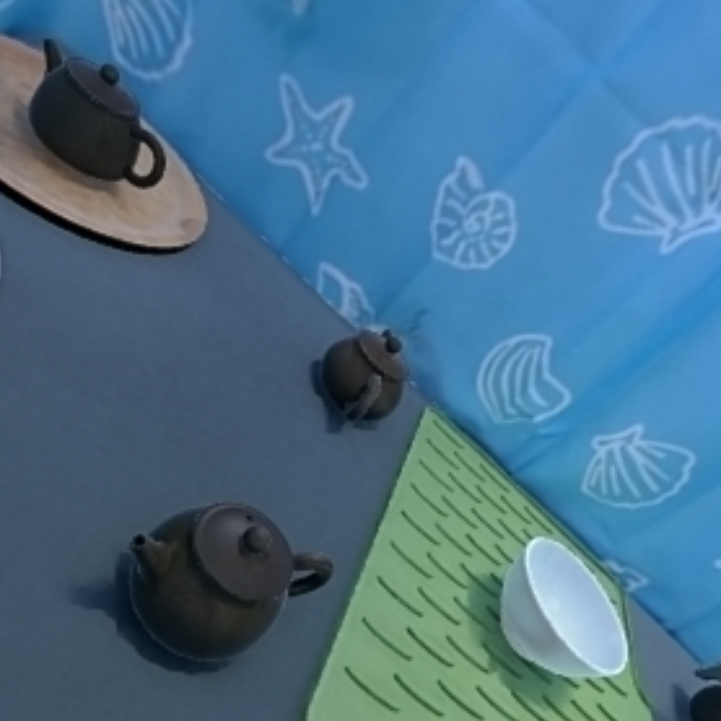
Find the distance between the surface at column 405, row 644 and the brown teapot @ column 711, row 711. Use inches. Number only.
14.6
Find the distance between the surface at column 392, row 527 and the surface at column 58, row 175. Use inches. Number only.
13.9
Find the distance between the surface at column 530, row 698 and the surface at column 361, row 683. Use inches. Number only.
6.6
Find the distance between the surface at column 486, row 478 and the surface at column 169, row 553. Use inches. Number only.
16.1
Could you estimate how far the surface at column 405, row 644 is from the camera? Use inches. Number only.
14.4
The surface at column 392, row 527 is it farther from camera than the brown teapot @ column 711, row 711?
No.
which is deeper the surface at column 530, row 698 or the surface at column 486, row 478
surface at column 486, row 478
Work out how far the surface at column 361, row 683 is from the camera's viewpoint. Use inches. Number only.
12.4
